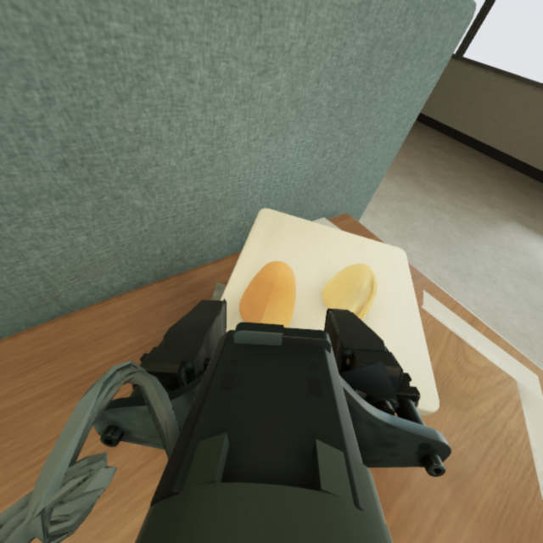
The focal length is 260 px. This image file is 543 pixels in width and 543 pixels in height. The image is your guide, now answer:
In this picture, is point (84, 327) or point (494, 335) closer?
point (84, 327)

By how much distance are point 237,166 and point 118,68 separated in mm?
122

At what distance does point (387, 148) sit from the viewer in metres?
0.42

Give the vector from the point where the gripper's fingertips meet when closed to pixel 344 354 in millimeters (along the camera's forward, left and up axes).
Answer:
(-44, -24, -4)

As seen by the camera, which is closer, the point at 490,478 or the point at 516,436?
the point at 490,478

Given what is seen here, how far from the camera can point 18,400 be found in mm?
195

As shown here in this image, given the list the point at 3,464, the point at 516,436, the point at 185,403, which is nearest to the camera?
the point at 185,403

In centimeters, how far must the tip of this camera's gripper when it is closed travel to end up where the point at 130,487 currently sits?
16.4

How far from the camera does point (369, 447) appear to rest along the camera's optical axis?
0.231 ft

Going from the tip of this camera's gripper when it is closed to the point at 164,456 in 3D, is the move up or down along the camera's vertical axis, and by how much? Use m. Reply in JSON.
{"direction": "down", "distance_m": 0.113}

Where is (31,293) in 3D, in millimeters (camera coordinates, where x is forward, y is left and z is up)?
(223, 209, -20)

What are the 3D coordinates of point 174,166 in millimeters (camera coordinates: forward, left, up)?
(221, 84, 91)

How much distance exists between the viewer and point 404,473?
0.21 m

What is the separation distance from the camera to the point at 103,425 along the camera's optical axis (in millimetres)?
72

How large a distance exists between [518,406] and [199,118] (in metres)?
0.43

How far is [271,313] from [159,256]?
188 millimetres

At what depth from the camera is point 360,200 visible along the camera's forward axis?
490 mm

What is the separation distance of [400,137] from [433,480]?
45.0cm

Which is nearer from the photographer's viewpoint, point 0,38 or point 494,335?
point 0,38

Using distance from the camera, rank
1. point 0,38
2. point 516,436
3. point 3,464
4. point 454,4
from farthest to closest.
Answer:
point 454,4, point 516,436, point 3,464, point 0,38

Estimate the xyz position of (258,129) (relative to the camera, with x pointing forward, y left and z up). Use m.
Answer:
(0.245, 0.013, 0.136)

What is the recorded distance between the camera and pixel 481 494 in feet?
0.70

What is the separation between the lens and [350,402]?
64 millimetres

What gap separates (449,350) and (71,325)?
40.7 cm

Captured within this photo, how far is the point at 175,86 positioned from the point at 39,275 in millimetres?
188

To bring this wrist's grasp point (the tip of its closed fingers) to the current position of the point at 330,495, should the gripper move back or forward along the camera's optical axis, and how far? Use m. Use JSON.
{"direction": "back", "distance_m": 0.103}

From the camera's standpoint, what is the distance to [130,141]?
0.19m
